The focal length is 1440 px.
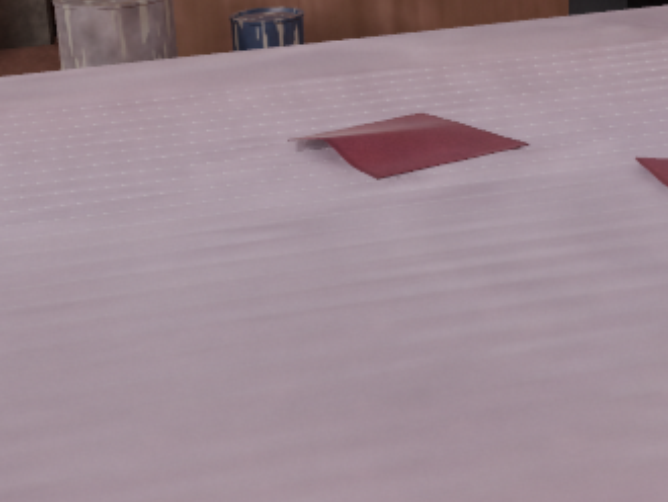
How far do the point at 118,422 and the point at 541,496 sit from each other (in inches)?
6.19

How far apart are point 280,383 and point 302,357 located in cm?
2.4

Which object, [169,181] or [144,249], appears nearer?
[144,249]

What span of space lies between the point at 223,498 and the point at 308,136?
1.369 ft

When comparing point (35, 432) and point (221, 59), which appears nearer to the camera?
point (35, 432)

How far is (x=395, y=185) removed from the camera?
2.530 feet

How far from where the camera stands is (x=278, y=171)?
0.806m

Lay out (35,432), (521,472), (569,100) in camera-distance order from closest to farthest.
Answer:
(521,472)
(35,432)
(569,100)

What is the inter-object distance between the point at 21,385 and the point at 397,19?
6.321 feet

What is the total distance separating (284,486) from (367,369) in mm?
93

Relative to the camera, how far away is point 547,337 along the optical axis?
578 millimetres

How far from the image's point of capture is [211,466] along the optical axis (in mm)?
490

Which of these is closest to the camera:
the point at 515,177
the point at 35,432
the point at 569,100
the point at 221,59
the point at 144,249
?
the point at 35,432

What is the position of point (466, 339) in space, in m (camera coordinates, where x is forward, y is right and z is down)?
(0.579, 0.053, 0.035)

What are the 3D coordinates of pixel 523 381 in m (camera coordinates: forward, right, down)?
(0.542, 0.070, 0.048)

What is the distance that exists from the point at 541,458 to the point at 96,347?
0.648 feet

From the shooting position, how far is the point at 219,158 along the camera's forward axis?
2.747 ft

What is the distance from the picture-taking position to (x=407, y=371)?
554 millimetres

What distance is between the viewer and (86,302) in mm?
635

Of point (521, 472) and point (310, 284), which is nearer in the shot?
point (521, 472)

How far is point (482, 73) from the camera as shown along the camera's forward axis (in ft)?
3.260

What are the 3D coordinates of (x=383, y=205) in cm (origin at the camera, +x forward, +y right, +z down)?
(74.2, 2.5, -2.3)

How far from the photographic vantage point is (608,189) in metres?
0.747
